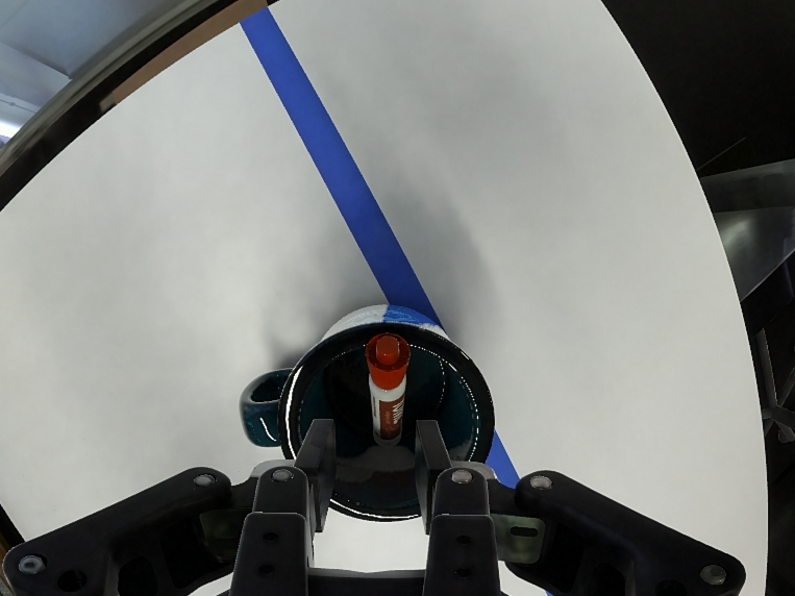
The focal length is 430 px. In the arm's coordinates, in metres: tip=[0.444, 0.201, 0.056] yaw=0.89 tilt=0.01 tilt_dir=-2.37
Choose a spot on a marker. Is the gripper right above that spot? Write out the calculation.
Marker: pixel (381, 414)
Going straight down, the gripper lands at: (377, 395)
Error right in the image: about 0.002 m
Error up in the image: about -0.017 m
Image right, in the arm's axes = (cos(yaw), sin(yaw)) = (cos(0.89), sin(0.89)) = (0.629, 0.777)
Image up, in the arm's axes = (-sin(yaw), cos(yaw)) = (-0.777, 0.629)
Move = error right * image right + error up * image up = 0.002 * (0.629, 0.777) + (-0.017) * (-0.777, 0.629) = (0.014, -0.009) m
New position = tip + move = (0.444, 0.201) + (0.014, -0.009) = (0.458, 0.192) m
Distance to move = sqrt(0.014^2 + (-0.009)^2) = 0.017 m
Lined up (within 0.02 m)? 0.017 < 0.02, so yes
